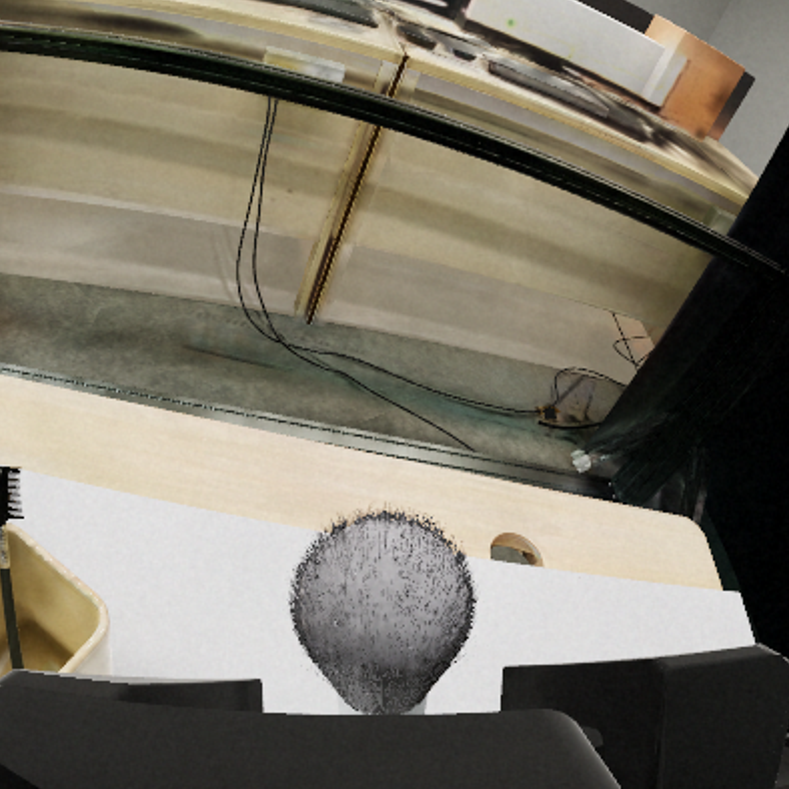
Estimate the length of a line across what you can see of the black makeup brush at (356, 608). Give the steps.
Real size ≈ 3.3 cm
Endpoints: (292, 608), (474, 608)
Size in the image = 474 - 292 = 182 px
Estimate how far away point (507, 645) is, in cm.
44.1
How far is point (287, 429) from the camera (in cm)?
140.7
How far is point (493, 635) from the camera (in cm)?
44.3
